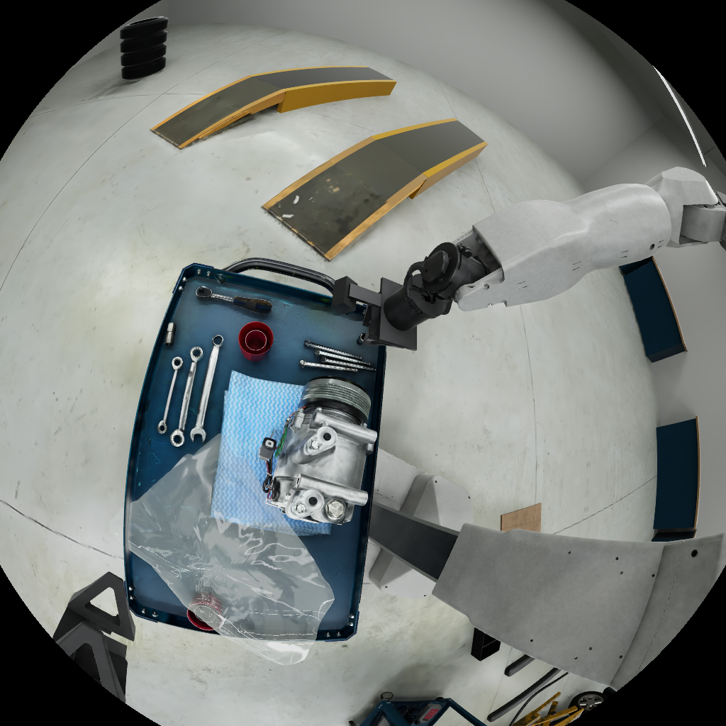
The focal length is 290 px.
the silver metal compressor near <333, 403> compared to the spot at <444, 245>, nearer: spot at <444, 245>
the silver combination wrench near <206, 392> z-depth (centimetres): 40.4
the clear plastic bag near <258, 591> to the dark handled ratchet near <262, 307> dist (centimetres): 46.7
the clear plastic bag near <258, 591> depth from viewpoint (centimetres): 32.2
the silver combination wrench near <206, 392> distance from the silver metal compressor near <333, 403> (centimetres): 20.9
